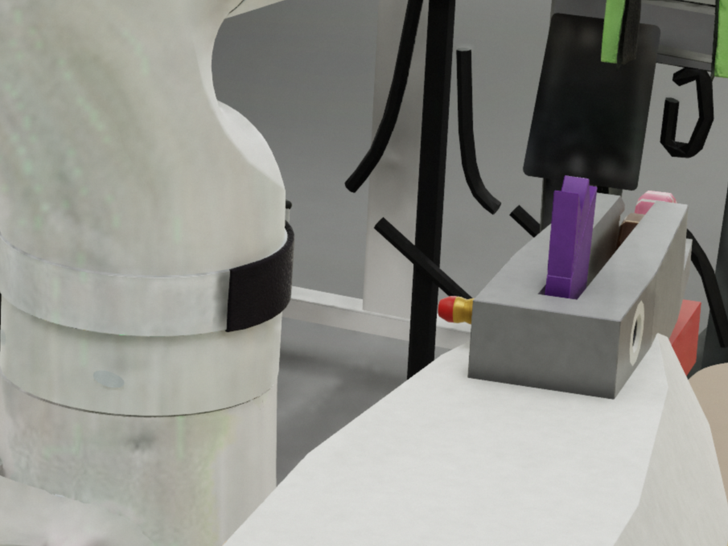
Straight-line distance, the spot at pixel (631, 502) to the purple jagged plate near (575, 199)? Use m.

0.12

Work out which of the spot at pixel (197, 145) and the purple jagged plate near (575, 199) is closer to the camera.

purple jagged plate near (575, 199)

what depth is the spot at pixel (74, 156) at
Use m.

1.21

